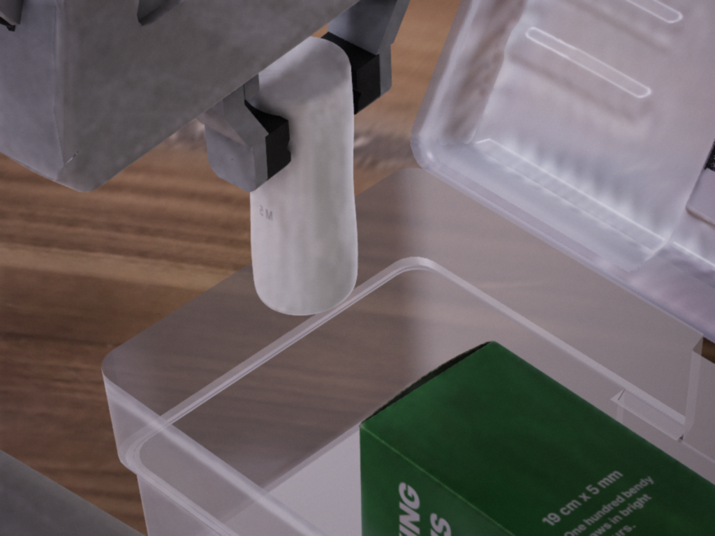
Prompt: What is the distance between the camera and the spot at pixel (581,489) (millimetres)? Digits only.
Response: 799

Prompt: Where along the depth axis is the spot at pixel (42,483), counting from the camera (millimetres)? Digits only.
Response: 367

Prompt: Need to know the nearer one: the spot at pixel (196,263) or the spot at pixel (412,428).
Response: spot at pixel (412,428)

